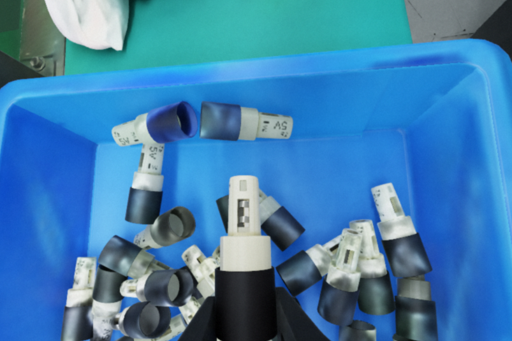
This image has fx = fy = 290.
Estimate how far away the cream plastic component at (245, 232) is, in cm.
10.3
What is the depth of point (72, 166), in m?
0.223
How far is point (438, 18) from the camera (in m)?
0.707
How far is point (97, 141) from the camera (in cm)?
24.4
